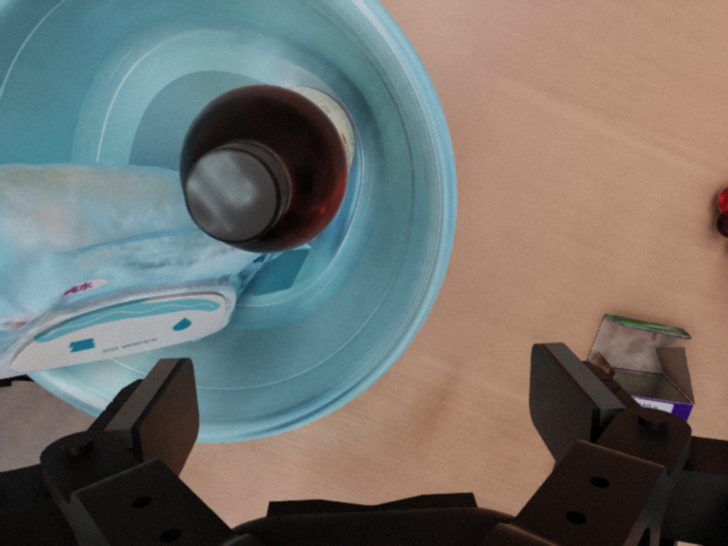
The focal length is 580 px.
Need depth of the dark bottle near (314, 166) from the camera. Give it in inches.

8 inches.

Which of these is closer to the viewer: the spot at (435, 269) or the spot at (561, 431)?

The spot at (561, 431).

I need to know: is the spot at (340, 149) nearer the camera than the spot at (45, 411) is? Answer yes or no.

Yes.

Say which is more distant from the camera: the spot at (354, 48) or the spot at (623, 338).

The spot at (623, 338).

Does the spot at (446, 90) sit beyond the 20 inches mark from the camera? Answer yes or no.

No.

How far is the spot at (354, 48) from the dark bottle near (314, 166)? Give it in inches.

4 inches.

Let me check the distance from the spot at (340, 149) to the spot at (623, 338). Give it in inches.

11 inches.

